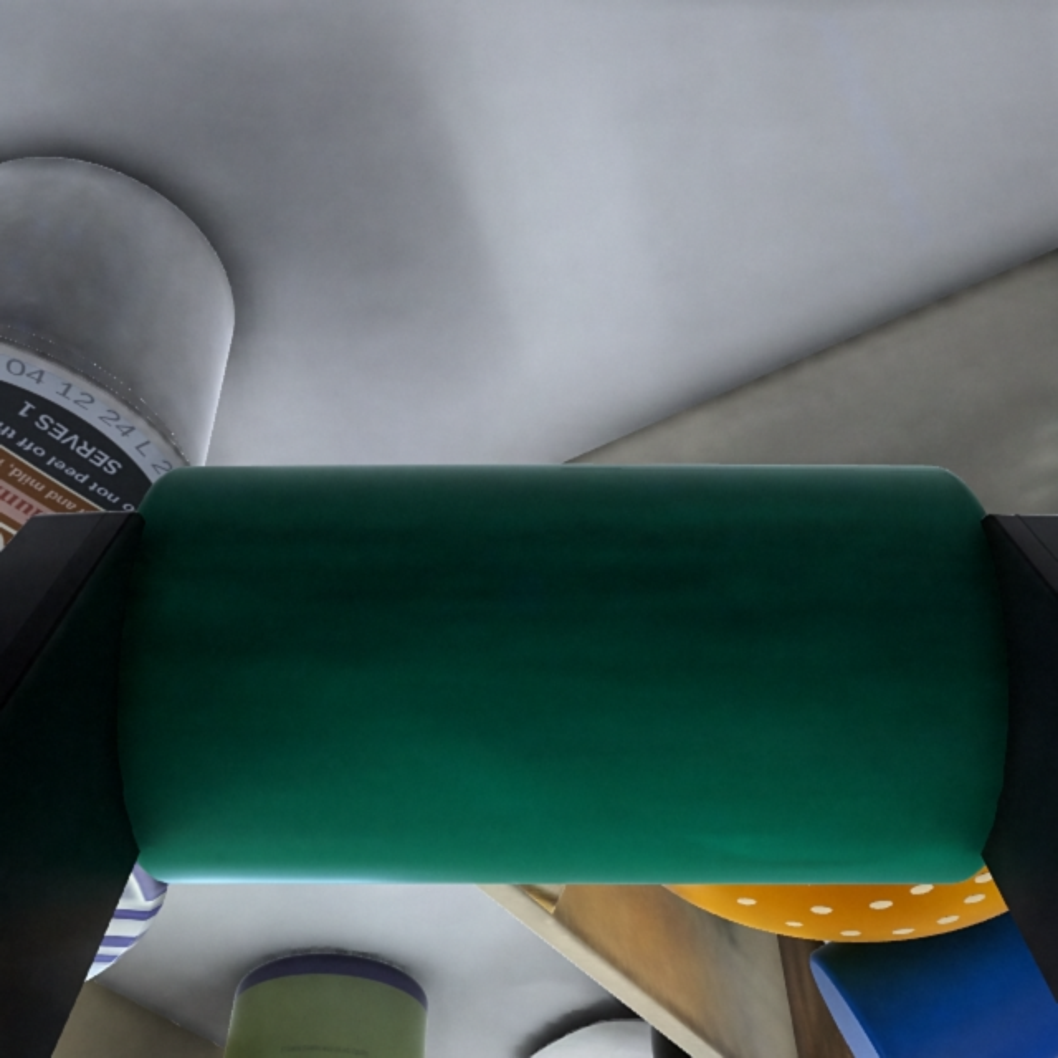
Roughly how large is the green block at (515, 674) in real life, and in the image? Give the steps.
Physical size ≈ 5.7 cm
Endpoints: (119, 674), (1007, 674)
Size in pixels = 1007 - 119 = 888 px
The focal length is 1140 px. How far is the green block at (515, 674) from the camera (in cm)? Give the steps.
Depth = focal length · physical size / size in pixels = 1140 · 5.7 / 888 = 7.3 cm
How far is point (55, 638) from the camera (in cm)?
6.3
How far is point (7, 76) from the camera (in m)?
0.132
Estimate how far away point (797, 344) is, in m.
0.159
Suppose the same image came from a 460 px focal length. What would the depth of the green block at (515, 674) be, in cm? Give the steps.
Depth = focal length · physical size / size in pixels = 460 · 5.7 / 888 = 3.0 cm
